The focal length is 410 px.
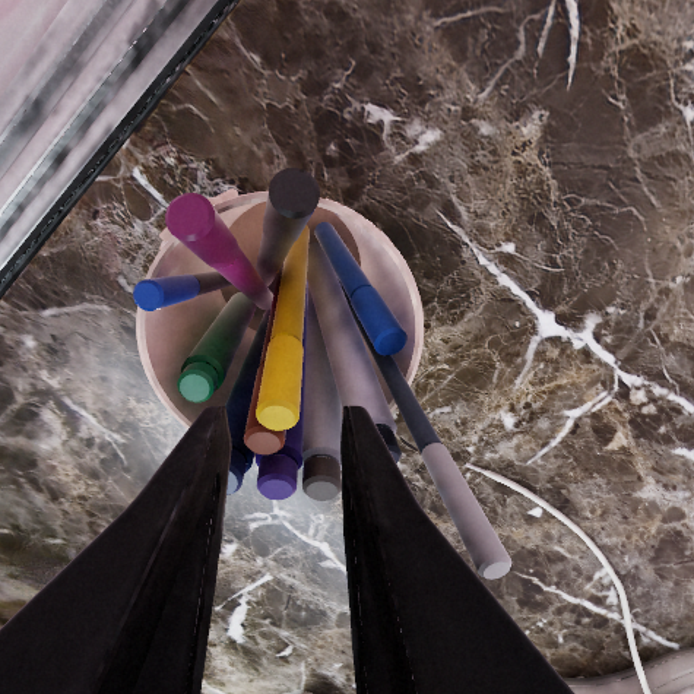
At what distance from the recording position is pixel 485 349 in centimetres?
27.0

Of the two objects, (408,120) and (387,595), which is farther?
(408,120)

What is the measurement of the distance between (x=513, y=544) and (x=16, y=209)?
409 millimetres

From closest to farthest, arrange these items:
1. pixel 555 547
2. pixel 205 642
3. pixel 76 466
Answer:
pixel 205 642, pixel 76 466, pixel 555 547

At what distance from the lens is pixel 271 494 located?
0.12 meters

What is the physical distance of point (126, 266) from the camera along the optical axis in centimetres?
22.1

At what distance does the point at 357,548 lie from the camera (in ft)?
0.29

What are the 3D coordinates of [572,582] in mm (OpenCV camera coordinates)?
(168, 178, 355)

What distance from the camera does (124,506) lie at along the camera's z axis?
0.927 feet

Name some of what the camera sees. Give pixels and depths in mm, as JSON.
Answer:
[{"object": "green marker", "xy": [215, 347], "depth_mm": 153}]

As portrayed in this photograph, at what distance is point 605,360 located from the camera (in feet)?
0.93

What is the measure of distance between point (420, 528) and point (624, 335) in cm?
26.8

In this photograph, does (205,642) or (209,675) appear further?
(209,675)

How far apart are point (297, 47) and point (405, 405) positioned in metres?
0.19

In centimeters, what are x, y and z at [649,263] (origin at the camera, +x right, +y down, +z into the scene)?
(17.5, -5.2, 26.1)

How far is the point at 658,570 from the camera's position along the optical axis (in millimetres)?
360

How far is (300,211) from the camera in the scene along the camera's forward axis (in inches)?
3.56

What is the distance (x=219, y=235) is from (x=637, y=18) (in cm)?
24.9
